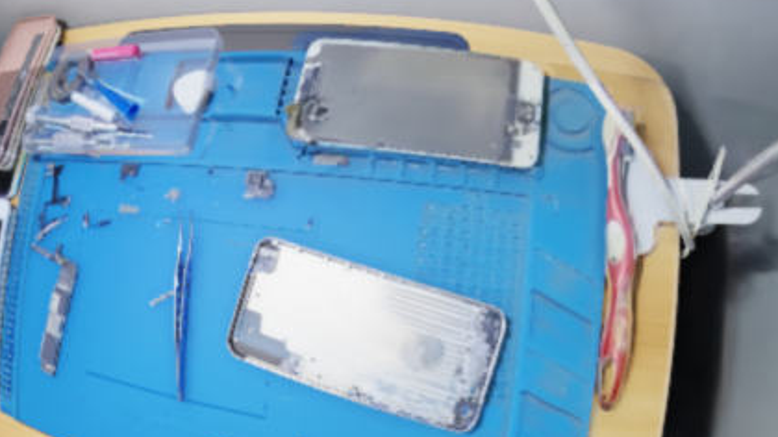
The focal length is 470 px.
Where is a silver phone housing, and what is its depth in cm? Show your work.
Position in the image: (402, 365)
Edges: (239, 296), (492, 375)
Size in pixels = sqrt((492 - 239)^2 + (375 - 296)^2) = 265 px
True size: about 15.9 cm
Distance = focal length * true size / size in pixels = 470 * 15.9 / 265 = 28.2 cm
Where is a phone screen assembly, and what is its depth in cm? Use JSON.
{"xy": [332, 108], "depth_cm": 27.6}
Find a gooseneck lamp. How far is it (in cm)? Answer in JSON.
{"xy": [758, 165], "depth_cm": 20.1}
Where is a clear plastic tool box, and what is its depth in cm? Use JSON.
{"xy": [184, 49], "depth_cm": 28.6}
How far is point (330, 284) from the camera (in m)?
0.27
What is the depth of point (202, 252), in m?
0.28
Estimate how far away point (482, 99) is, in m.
0.28
